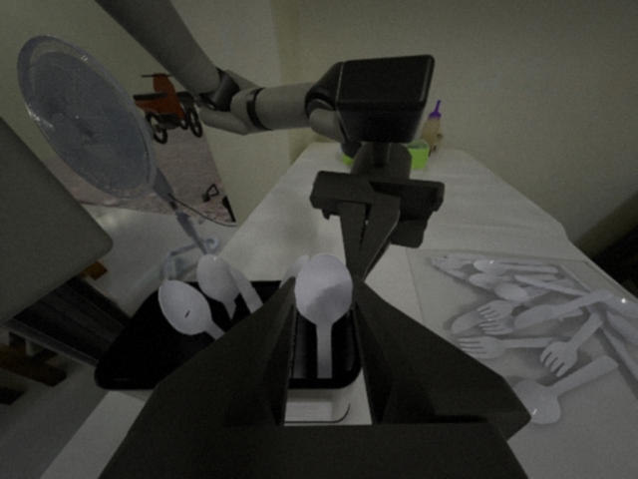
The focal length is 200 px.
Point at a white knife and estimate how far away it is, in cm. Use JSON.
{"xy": [252, 296], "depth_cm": 17.6}
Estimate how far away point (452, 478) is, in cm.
3.1
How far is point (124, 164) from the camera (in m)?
0.612
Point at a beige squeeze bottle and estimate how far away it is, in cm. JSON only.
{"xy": [429, 127], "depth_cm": 74.7}
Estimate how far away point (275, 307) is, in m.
0.077
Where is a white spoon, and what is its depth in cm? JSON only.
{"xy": [321, 306], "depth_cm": 12.4}
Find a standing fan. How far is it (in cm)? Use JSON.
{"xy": [69, 126], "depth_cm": 56.5}
